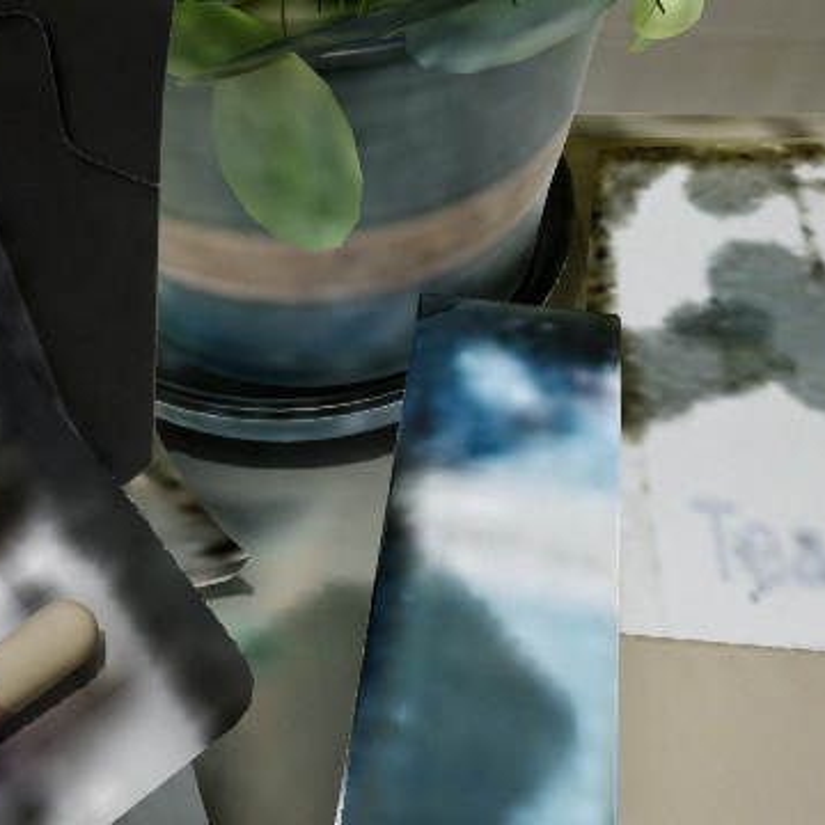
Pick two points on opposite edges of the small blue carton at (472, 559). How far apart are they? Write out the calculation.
Real span ≈ 4.3 cm
Opposite edges: (378, 559), (618, 561)
Span in the image = √((618 - 378)² + (561 - 559)²) = 240 px
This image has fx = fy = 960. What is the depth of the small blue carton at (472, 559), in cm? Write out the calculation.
Distance from the camera = focal length · real span / span in the image = 960 · 4.3 / 240 = 17.2 cm
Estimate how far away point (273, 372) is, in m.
0.234
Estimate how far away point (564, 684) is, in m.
0.159
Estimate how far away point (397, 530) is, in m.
0.177
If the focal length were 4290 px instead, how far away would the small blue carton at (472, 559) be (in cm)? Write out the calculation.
Distance from the camera = focal length · real span / span in the image = 4290 · 4.3 / 240 = 76.9 cm
